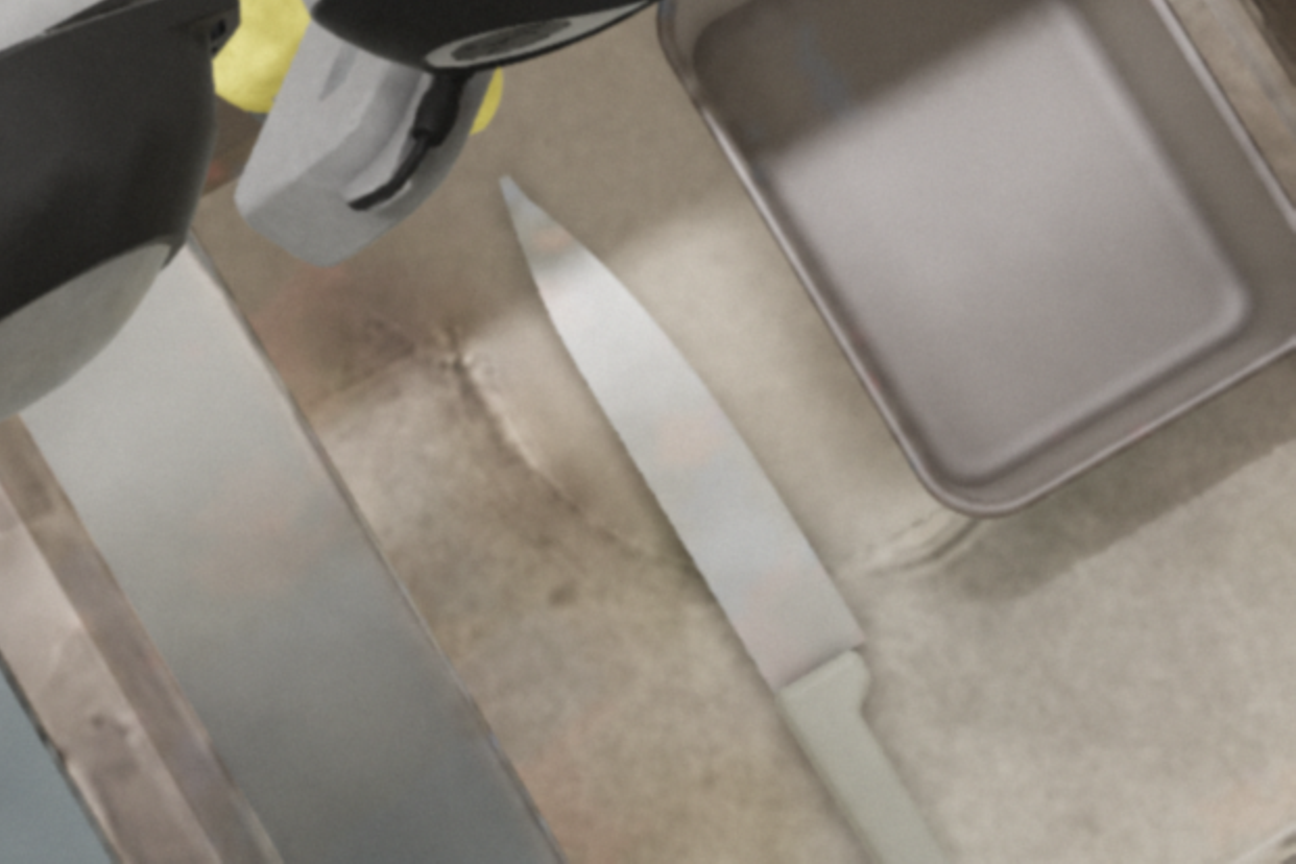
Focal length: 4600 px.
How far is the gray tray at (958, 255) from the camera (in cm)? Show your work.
Real span: about 18.1 cm
Edge pixels: (797, 275), (1191, 39)
Span in the image = sqrt((1191 - 797)^2 + (275 - 39)^2) = 459 px
Distance = focal length * real span / span in the image = 4600 * 18.1 / 459 = 181.4 cm
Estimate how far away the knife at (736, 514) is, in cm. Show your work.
Real span: about 4.1 cm
Edge pixels: (684, 545), (776, 491)
Span in the image = sqrt((776 - 684)^2 + (545 - 491)^2) = 107 px
Distance = focal length * real span / span in the image = 4600 * 4.1 / 107 = 176.3 cm
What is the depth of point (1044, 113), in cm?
181.8
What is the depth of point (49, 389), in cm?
81.5
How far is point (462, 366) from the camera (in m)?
1.780
